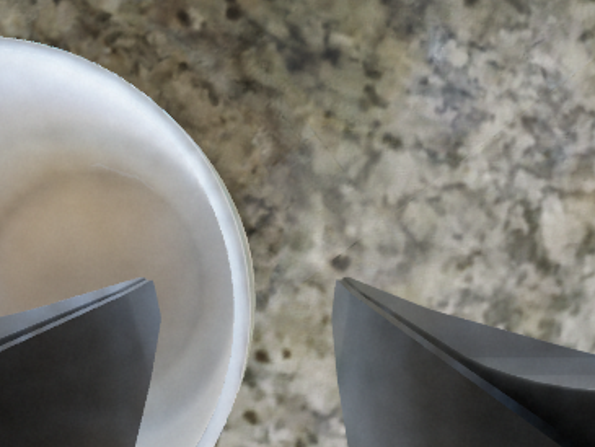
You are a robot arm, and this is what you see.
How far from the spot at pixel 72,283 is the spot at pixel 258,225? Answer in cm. about 7.0 centimeters
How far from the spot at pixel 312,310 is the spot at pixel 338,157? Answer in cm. about 5.8 centimeters
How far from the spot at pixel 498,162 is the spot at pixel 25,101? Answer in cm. about 16.3 centimeters
